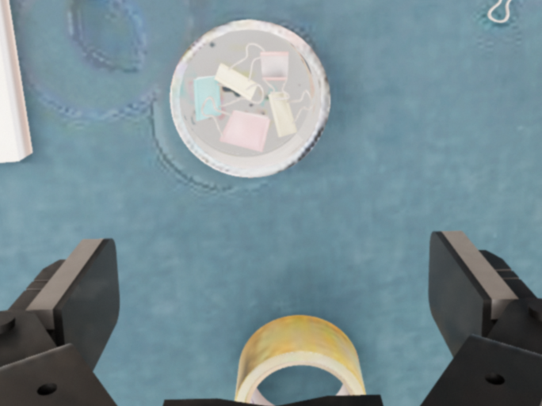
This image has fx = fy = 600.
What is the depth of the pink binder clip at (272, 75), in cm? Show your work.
Physical size ≈ 1.8 cm
Edges: (262, 76), (287, 75)
Size in the image = √((287 − 262)² + (76 − 75)²) = 25 px
Depth = focal length × physical size / size in the image = 600 × 1.8 / 25 = 43.2 cm
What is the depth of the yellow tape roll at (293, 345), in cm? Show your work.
Physical size ≈ 9.2 cm
Edges: (238, 366), (356, 351)
Size in the image = √((356 − 238)² + (366 − 351)²) = 119 px
Depth = focal length × physical size / size in the image = 600 × 9.2 / 119 = 46.4 cm
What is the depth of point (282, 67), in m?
0.430
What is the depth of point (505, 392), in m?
0.075
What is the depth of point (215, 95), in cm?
43.7
